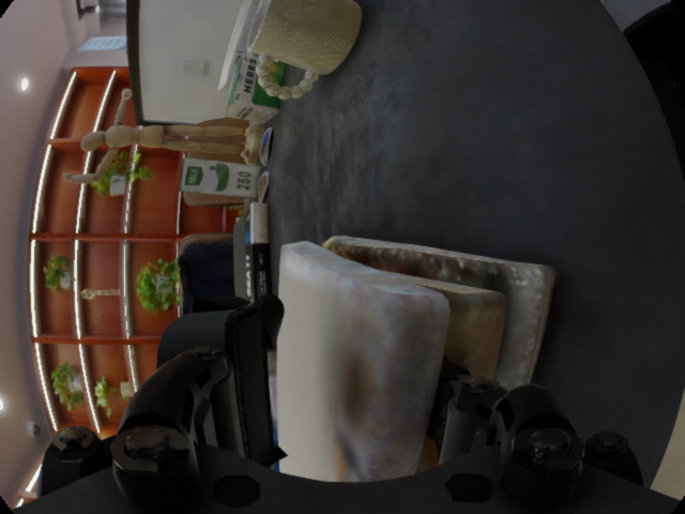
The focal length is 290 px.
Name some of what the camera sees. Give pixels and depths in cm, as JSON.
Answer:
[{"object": "cream mug", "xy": [316, 28], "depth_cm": 19.4}, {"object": "wooden art mannequin", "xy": [150, 133], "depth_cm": 36.7}]

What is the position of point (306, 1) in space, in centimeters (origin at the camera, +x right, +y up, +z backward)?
(-3.1, 21.9, -17.7)

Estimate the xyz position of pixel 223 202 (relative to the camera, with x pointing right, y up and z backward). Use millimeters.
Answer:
(-436, 197, -976)

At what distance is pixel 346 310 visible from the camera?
0.09 metres

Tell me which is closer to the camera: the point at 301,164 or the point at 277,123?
the point at 301,164

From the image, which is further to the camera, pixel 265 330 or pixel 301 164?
pixel 301 164

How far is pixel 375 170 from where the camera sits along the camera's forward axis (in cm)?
19.7

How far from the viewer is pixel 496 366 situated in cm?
9.9

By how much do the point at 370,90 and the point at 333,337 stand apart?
0.19 meters

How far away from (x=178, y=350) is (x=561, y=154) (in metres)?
0.15

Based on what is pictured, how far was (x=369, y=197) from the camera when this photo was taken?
20.3 centimetres

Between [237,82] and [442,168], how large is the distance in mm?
350

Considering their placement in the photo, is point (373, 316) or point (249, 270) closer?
point (373, 316)

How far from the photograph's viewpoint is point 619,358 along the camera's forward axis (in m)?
0.07

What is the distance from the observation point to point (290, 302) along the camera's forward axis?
0.16 meters

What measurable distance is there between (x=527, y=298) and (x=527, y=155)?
0.206 feet

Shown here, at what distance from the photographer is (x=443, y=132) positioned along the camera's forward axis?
0.14 meters

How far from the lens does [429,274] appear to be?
5.08 inches
